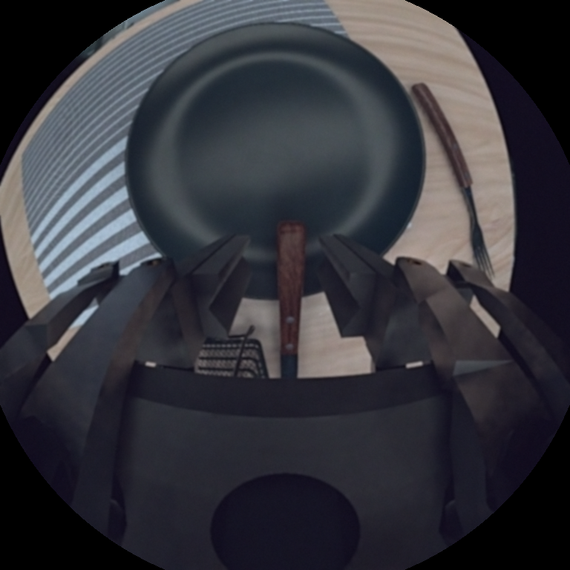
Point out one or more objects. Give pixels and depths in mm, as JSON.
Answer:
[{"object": "knife", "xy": [292, 266], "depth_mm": 115}, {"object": "black wire utensil holder", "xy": [237, 364], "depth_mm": 124}, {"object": "fork", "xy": [456, 158], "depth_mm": 114}]

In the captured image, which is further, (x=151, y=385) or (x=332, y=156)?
(x=332, y=156)

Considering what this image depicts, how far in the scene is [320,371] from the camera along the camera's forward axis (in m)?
0.202

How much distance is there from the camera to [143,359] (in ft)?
0.165

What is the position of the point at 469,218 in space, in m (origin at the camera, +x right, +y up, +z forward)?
(0.175, 0.063, 0.142)

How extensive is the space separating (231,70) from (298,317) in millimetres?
186

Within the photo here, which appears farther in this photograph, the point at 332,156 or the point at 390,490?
the point at 332,156

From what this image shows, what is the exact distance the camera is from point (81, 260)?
0.156 metres

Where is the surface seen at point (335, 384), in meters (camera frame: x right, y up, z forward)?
(0.005, -0.010, 0.020)

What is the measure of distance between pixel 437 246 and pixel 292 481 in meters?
0.201

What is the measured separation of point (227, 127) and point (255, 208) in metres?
0.063

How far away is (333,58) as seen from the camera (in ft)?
0.283

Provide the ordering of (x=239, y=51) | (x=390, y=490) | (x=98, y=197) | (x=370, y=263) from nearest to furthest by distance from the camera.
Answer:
(x=390, y=490) → (x=370, y=263) → (x=239, y=51) → (x=98, y=197)

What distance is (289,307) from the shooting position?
0.429 feet

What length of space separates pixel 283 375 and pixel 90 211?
0.249 meters

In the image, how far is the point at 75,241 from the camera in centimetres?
14.8

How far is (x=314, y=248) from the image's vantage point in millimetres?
144

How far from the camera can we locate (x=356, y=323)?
0.197ft
